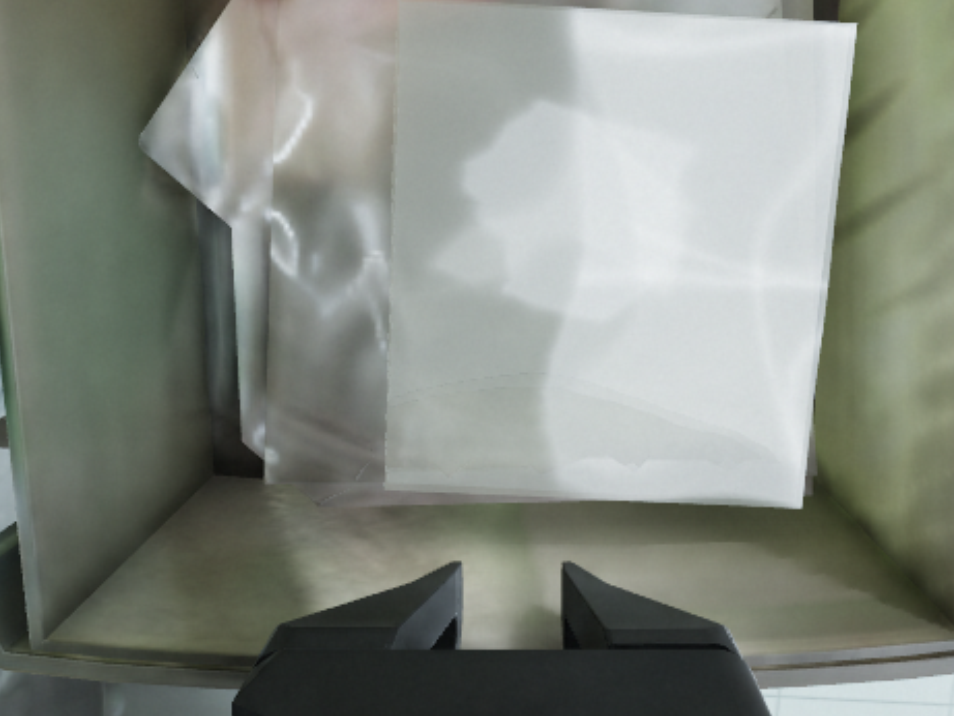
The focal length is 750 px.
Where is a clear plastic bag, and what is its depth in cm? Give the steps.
Position in the image: (582, 243)
Edge pixels: (601, 498), (627, 10)
Size in pixels = √((627 − 601)² + (498 − 10)²) = 489 px
Actual size ≈ 13.0 cm
Distance from the camera = focal length × actual size ÷ size in pixels = 750 × 13.0 ÷ 489 = 19.9 cm
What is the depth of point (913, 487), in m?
0.194
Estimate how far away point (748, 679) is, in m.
0.100
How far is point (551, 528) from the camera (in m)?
0.230
